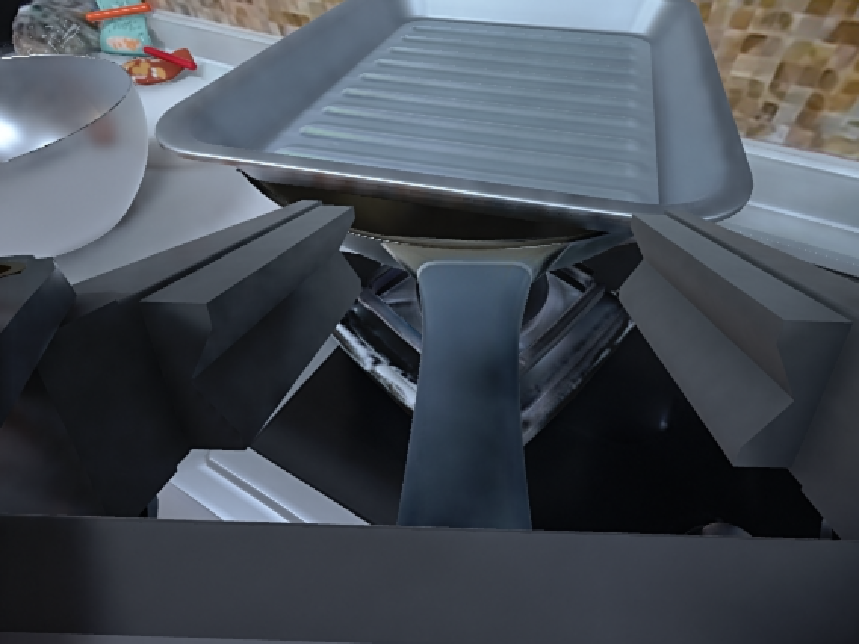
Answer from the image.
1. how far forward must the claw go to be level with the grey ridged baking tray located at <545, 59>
11.9 inches.
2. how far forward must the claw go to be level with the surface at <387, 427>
5.8 inches.
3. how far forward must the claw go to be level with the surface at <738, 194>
3.0 inches.
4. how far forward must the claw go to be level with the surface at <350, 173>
3.5 inches.
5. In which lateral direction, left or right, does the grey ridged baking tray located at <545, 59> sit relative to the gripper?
Right.
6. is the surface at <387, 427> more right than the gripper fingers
No.
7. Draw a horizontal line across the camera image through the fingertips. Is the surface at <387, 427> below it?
Yes.
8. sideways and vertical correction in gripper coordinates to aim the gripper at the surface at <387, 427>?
Left by 3.0 inches, down by 7.2 inches.
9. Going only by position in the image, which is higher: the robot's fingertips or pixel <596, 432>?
The robot's fingertips.
